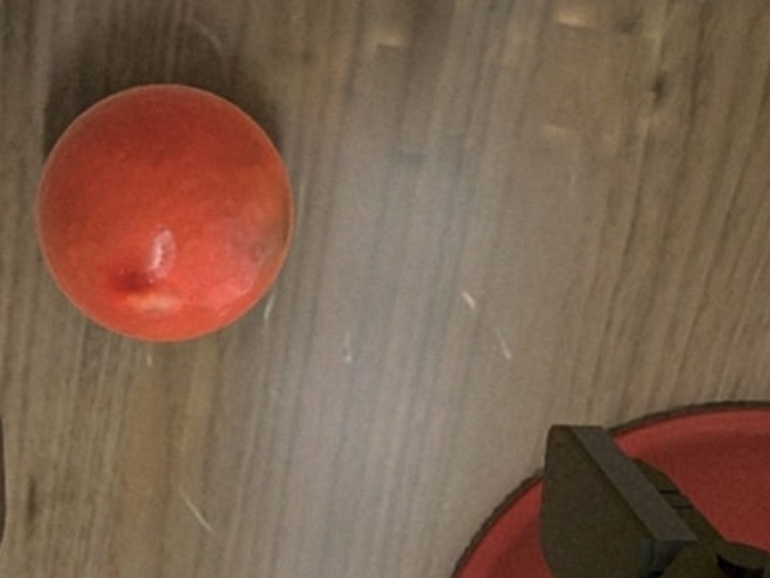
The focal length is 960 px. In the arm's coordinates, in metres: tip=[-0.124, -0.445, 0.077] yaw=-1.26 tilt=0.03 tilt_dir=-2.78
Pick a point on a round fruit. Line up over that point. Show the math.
Round fruit: pixel (197, 240)
Spot straight below the gripper: (271, 280)
Error right in the picture ≈ -0.015 m
Error up in the picture ≈ 0.024 m
Picture right, in the arm's axes = (cos(yaw), sin(yaw)) = (cos(-1.26), sin(-1.26)) = (0.306, -0.952)
Picture up, in the arm's axes = (-sin(yaw), cos(yaw)) = (0.952, 0.306)
Move = error right × picture right + error up × picture up = -0.015 × (0.306, -0.952) + 0.024 × (0.952, 0.306) = (0.018, 0.022) m
Goal = tip + move = (-0.124, -0.445) + (0.018, 0.022) = (-0.106, -0.423) m
Length of the move = √(0.018² + 0.022²) = 0.028 m
Lined up already (within 0.02 m)? 0.028 ≥ 0.02, so no
